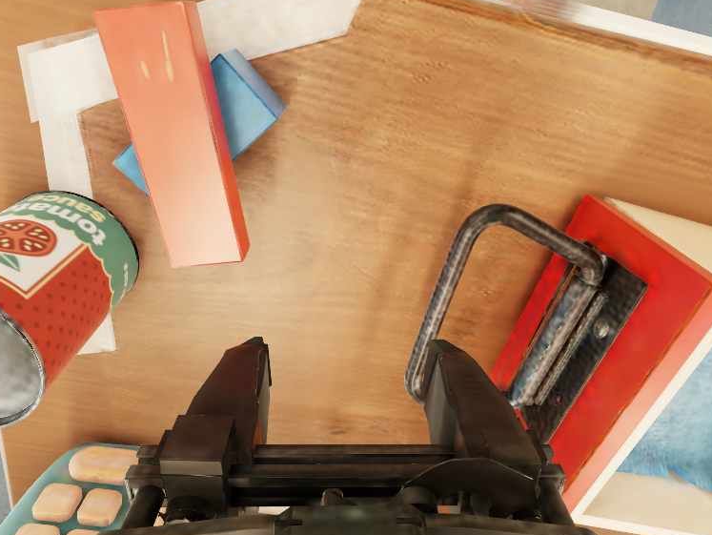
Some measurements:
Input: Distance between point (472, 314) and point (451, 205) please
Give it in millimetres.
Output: ~62 millimetres
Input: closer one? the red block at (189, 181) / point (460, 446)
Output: point (460, 446)
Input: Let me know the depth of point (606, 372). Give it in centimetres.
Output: ~17.5 centimetres
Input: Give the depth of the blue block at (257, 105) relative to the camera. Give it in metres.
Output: ~0.171 metres
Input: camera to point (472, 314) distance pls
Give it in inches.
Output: ~9.7 inches
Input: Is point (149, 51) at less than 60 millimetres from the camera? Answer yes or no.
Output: no
